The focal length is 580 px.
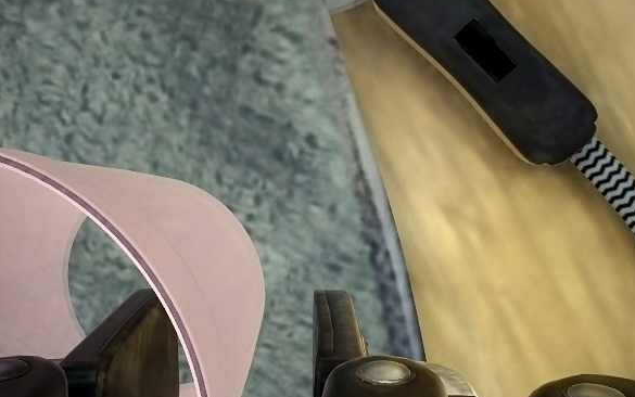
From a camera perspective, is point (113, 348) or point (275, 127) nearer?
point (113, 348)

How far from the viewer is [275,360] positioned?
146 millimetres

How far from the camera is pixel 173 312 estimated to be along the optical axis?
0.072 meters

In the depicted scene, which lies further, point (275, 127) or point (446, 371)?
point (275, 127)

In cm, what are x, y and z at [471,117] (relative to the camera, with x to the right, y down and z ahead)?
(3.8, -2.0, 14.6)

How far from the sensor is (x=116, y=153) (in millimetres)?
148

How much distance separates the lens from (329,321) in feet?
0.264

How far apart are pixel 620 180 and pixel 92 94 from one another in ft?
0.421

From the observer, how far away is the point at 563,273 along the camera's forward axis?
0.147 meters

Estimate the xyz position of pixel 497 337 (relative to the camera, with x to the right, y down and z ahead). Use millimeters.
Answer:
(47, 36, 151)

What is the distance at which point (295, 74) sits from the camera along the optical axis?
135mm

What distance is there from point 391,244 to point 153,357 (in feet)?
0.214

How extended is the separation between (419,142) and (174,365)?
0.082 metres

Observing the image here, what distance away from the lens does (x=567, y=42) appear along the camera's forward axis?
0.141m

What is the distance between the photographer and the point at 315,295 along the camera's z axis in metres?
0.096

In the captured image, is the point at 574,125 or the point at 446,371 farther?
the point at 574,125

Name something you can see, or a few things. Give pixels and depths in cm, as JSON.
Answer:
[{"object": "lamp cord", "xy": [504, 62], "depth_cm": 12.8}]

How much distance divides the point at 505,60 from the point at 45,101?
0.372 ft
